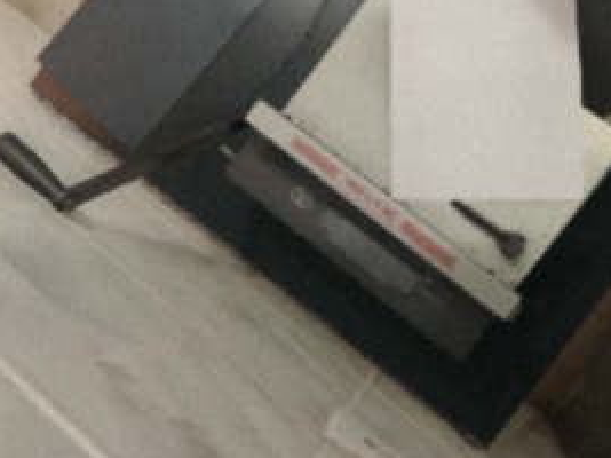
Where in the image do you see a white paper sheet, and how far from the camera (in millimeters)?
(522, 83), 864 millimeters

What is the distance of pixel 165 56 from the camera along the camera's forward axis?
105.2 centimetres

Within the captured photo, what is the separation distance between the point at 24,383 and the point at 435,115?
1.949 ft

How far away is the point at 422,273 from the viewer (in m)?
0.875

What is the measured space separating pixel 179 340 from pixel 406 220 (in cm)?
29.7

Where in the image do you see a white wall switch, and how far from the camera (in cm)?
[353, 422], 73.4 cm

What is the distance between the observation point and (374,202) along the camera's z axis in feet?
2.726

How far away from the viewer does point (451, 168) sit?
0.884 m

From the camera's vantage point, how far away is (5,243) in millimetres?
583

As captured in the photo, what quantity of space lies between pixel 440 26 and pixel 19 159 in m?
0.498

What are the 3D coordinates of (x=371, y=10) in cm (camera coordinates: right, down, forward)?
(8.1, -26.8, 90.6)

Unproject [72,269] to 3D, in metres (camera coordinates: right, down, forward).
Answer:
(-0.194, 0.033, 0.627)

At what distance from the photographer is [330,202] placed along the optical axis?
2.946ft

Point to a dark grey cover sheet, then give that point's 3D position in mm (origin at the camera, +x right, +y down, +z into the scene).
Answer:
(113, 62), at (-278, -240, 1070)

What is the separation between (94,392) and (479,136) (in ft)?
1.844

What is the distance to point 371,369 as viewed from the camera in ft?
3.294

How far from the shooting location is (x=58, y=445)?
0.403 m
